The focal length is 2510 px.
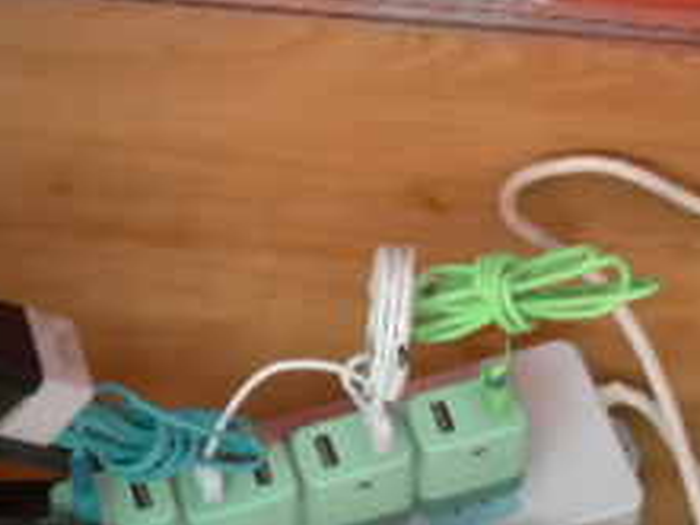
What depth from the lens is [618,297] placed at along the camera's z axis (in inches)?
32.25

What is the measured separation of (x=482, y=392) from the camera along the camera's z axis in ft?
2.851

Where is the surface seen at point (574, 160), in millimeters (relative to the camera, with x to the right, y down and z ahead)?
(90, -41, 1007)

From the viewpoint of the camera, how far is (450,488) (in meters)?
0.885

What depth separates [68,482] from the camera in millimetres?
846

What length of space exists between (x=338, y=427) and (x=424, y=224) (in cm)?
16.4

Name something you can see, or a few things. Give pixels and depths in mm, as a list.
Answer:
- green plug (141,494): 843 mm

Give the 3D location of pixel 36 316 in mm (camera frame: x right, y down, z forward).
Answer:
(-94, 16, 759)

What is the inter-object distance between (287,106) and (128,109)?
66 millimetres

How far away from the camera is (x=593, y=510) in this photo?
90.1cm

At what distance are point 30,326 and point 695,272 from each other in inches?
13.33

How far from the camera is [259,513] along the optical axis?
85.6 centimetres

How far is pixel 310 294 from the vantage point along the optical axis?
3.255ft

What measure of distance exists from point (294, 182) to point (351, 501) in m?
0.194

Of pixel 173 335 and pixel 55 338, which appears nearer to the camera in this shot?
pixel 55 338

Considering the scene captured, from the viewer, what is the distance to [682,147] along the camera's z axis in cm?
103.4
